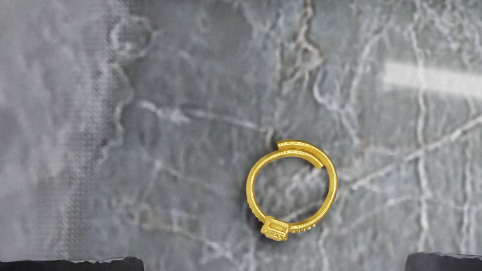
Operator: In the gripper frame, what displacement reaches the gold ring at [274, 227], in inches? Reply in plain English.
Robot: Move the gripper 0.1 in to the right, 1.1 in down and 1.5 in forward.
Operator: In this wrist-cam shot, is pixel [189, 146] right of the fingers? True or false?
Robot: False
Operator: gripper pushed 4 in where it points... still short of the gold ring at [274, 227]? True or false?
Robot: False
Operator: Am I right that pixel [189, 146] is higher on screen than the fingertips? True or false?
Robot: True.
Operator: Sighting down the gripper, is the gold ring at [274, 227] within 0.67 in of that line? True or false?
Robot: False
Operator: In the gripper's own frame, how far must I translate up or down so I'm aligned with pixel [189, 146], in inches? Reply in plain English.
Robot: The up/down move of the end effector in its own frame that lines it up with pixel [189, 146] is 0.7 in down.
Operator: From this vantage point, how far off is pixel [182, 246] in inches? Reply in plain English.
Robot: It's roughly 5.5 in from the lens.
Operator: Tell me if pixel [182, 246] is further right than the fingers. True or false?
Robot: False
